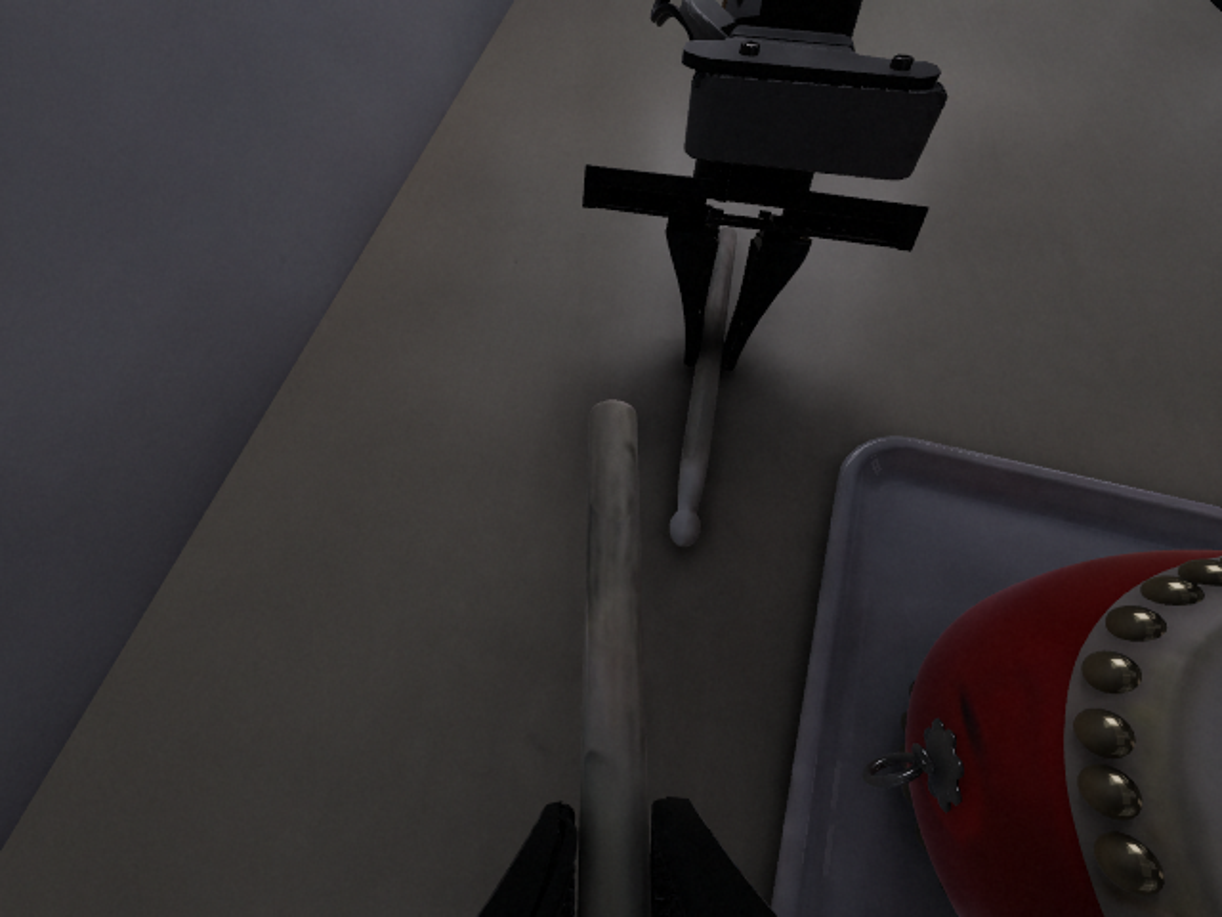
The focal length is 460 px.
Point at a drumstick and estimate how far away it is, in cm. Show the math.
Position in the image: (606, 751)
Endpoints: (582, 658), (643, 658)
Size in the image = 643 - 582 = 61 px
Real size ≈ 1.4 cm
Distance = focal length * real size / size in the image = 460 * 1.4 / 61 = 10.6 cm
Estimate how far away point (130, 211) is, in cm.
21.7
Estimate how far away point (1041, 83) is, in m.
0.389
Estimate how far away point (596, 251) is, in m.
0.340
